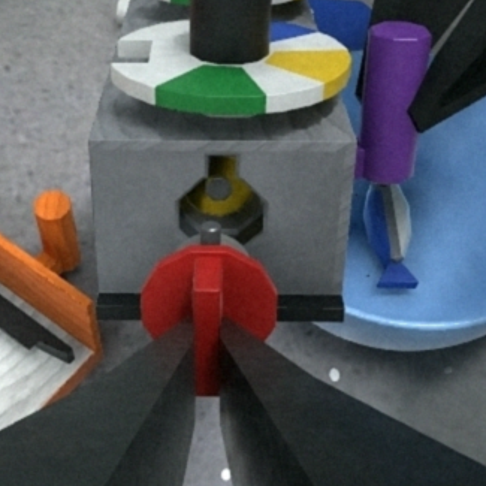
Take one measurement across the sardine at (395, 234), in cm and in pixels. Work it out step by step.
Real size ≈ 1.7 cm
Edge pixels: (367, 238), (411, 233)
Size in the image = √((411 − 367)² + (238 − 233)²) = 44 px
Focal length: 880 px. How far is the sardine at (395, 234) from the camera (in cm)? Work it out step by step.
Depth = focal length × real size / size in the image = 880 × 1.7 / 44 = 34.0 cm
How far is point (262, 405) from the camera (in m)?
0.115
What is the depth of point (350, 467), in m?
0.094
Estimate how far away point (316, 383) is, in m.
0.123
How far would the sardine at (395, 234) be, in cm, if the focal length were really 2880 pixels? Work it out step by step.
Depth = focal length × real size / size in the image = 2880 × 1.7 / 44 = 111.3 cm
